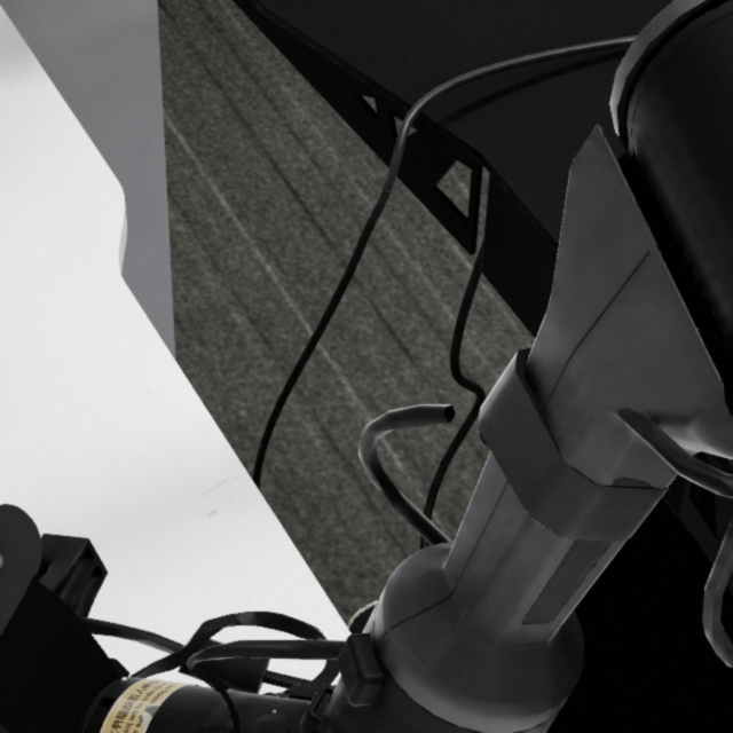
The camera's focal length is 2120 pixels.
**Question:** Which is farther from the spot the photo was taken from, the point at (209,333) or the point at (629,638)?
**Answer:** the point at (209,333)

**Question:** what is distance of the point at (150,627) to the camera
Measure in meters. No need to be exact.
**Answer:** about 0.86 meters

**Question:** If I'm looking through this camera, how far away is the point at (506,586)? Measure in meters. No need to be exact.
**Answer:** about 0.52 meters

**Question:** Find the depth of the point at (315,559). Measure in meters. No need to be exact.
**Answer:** about 1.78 meters

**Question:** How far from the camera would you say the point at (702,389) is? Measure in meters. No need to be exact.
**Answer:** about 0.44 meters

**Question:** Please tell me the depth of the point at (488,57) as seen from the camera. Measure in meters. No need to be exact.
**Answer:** about 1.04 meters

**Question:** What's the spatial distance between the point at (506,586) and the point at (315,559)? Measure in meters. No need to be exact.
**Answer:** about 1.26 meters

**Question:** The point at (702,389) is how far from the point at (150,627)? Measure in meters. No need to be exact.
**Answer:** about 0.46 meters

